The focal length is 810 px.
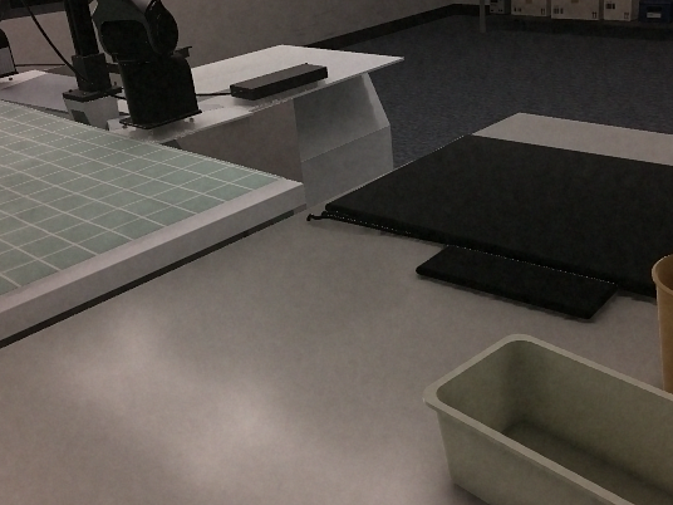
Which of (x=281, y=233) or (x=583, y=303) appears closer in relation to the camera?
(x=583, y=303)

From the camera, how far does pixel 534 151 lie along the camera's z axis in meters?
0.977

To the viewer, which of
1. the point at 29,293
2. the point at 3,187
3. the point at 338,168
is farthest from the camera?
the point at 338,168

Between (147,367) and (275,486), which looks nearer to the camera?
(275,486)

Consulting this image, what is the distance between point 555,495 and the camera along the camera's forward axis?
0.412 meters

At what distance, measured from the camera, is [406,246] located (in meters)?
0.798

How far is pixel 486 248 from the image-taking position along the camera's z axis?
2.479ft

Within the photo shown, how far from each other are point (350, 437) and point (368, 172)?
129.4cm

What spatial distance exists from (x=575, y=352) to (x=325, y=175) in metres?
1.141

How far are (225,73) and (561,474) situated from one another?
1448 mm

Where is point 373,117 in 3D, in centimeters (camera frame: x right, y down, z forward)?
(8.2, -29.7, 178.5)

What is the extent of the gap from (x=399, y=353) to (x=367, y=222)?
253 mm

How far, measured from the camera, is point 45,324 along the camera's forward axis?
0.777 m

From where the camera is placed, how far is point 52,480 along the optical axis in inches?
20.97

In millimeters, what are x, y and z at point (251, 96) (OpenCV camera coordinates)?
(-150, -277, 1442)

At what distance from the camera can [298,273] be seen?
0.770 metres

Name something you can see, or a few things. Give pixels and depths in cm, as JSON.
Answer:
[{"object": "phone", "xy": [580, 295], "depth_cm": 65.9}]

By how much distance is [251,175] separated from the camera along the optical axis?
0.954 meters
